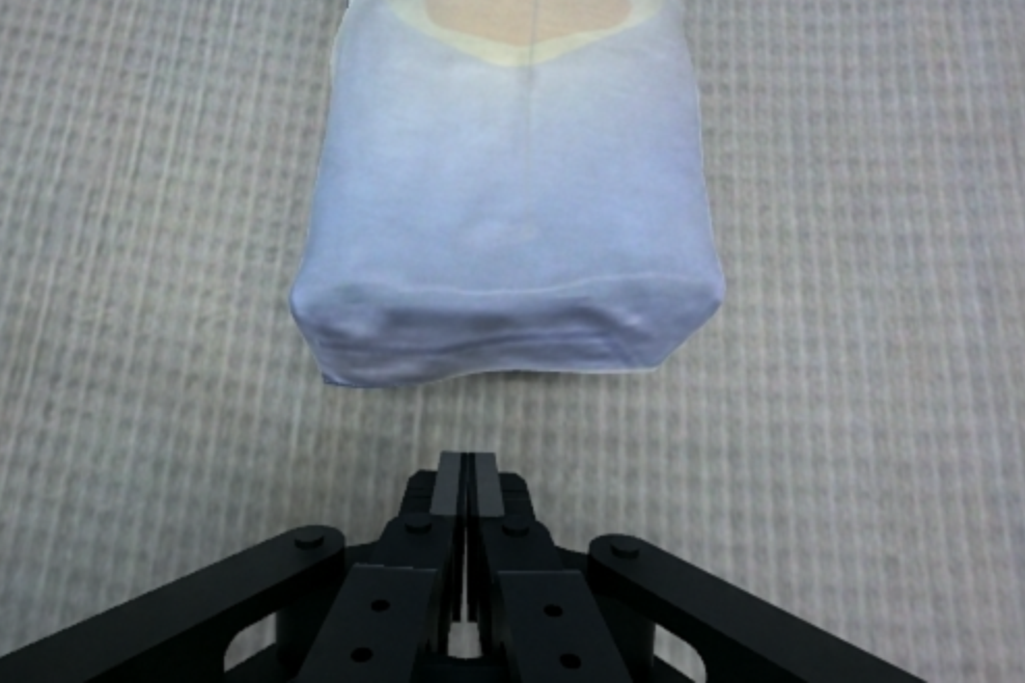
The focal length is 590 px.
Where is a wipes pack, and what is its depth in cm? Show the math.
Pixel: (501, 235)
Opposite edges: (319, 161), (703, 161)
Span in the image = 703 - 319 = 384 px
Actual span: about 9.7 cm
Distance = focal length * actual span / span in the image = 590 * 9.7 / 384 = 14.9 cm
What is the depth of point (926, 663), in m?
0.209
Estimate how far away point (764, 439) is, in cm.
22.8
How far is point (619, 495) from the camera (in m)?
0.223
